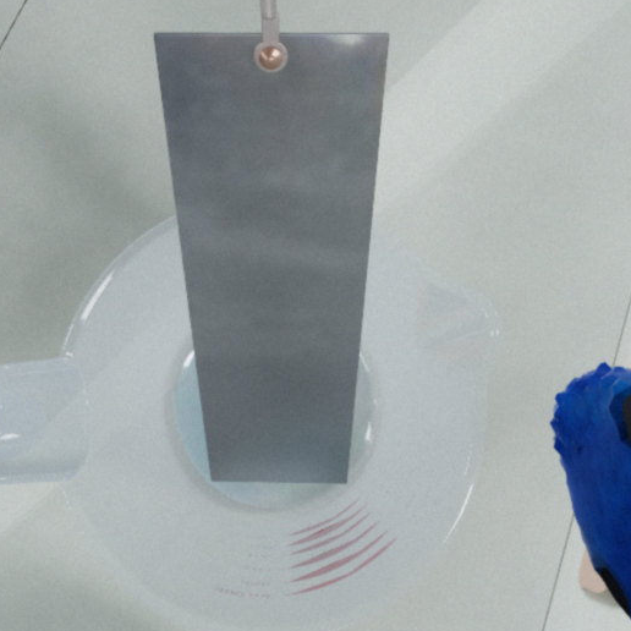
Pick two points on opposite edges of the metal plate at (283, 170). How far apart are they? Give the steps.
Real size: about 4.3 cm
Opposite edges: (165, 122), (381, 119)
Apparent size = sqrt((381 - 165)^2 + (122 - 119)^2) = 216 px
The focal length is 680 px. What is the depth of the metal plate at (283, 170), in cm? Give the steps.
Depth = focal length * real size / apparent size = 680 * 4.3 / 216 = 13.5 cm
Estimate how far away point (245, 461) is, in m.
0.21
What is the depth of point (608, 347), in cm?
23.2
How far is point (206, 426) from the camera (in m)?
0.20
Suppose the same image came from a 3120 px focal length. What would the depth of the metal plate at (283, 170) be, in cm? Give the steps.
Depth = focal length * real size / apparent size = 3120 * 4.3 / 216 = 62.1 cm
